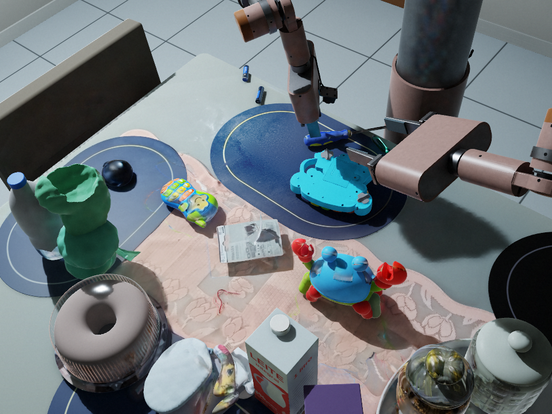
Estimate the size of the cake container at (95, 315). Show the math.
True size ≈ 16.9 cm
Opposite edges: (59, 358), (149, 298)
Apparent size = √((149 - 59)² + (358 - 298)²) = 108 px
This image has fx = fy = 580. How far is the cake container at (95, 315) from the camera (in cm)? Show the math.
Depth = focal length · true size / apparent size = 580 · 16.9 / 108 = 90.8 cm
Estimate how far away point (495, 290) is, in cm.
102.1
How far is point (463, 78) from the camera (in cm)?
132.1
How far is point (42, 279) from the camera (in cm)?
112.1
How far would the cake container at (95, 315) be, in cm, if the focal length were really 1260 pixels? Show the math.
Depth = focal length · true size / apparent size = 1260 · 16.9 / 108 = 197.2 cm
